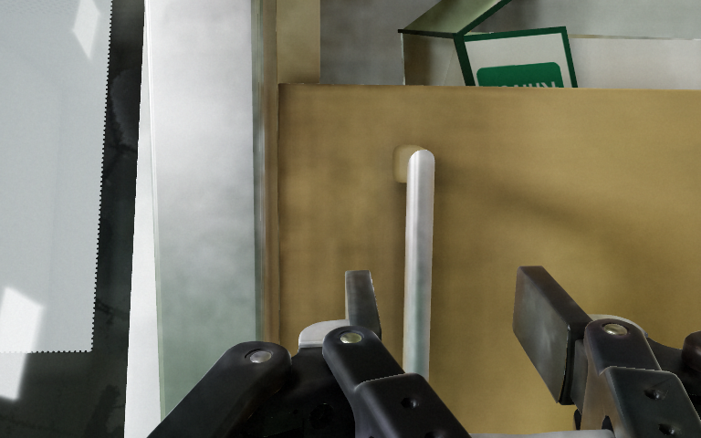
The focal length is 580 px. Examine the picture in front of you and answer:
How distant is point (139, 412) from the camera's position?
0.353 meters

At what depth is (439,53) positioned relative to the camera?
307mm

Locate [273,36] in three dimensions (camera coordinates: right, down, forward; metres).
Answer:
(-0.033, -0.079, 0.249)

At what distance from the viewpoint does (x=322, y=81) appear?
2.523ft

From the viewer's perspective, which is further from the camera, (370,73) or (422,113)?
(370,73)

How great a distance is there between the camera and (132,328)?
360 millimetres

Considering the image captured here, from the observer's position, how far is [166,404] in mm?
205

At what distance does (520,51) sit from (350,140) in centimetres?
9.3

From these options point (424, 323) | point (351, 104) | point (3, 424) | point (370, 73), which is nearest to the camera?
point (424, 323)

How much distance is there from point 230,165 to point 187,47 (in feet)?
0.133

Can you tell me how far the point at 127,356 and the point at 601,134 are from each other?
0.295m

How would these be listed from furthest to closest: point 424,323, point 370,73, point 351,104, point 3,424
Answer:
point 370,73, point 3,424, point 351,104, point 424,323

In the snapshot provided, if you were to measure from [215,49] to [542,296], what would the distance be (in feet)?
0.416

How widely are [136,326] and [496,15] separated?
1.708 feet

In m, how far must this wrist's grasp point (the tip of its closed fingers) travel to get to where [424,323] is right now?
0.033

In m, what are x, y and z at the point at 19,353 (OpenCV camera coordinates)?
(-0.203, 0.083, 0.354)

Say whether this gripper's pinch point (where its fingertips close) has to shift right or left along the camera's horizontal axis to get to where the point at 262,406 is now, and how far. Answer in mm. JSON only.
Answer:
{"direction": "left", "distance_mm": 44}

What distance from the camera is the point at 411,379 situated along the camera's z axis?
0.324 ft

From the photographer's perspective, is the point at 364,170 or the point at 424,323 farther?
the point at 364,170

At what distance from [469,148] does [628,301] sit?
0.094m

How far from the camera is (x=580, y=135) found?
23.0cm

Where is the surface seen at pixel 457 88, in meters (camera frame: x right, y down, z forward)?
(0.042, -0.051, 0.225)

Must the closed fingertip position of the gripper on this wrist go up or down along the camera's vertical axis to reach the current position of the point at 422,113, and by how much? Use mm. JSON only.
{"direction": "up", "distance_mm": 64}

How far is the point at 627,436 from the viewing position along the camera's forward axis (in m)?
0.086

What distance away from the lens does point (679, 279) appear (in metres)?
0.241

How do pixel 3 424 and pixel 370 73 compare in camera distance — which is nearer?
pixel 3 424

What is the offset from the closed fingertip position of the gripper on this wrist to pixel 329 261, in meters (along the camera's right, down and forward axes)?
(-0.035, -0.006, 0.061)
